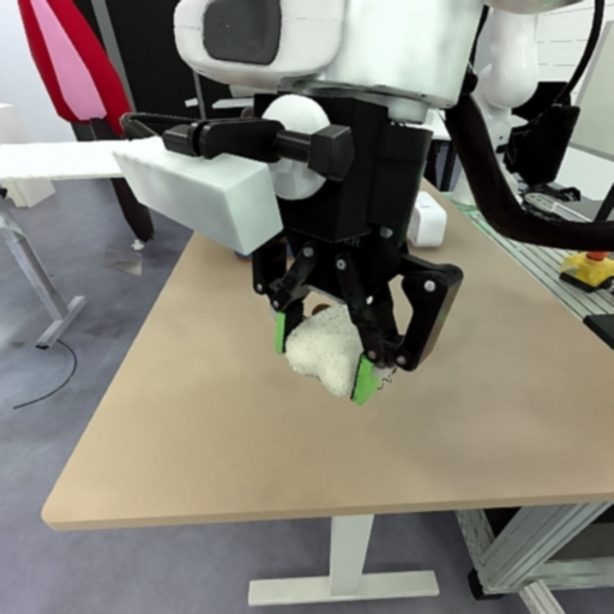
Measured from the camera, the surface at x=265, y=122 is 119 mm away.
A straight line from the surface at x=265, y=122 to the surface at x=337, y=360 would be 154 mm long.
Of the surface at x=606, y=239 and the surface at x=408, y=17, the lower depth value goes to the surface at x=408, y=17.
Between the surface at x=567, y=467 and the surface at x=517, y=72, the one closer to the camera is the surface at x=567, y=467.
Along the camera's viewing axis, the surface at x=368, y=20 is 124 mm out.
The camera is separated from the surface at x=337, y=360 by 229 mm.
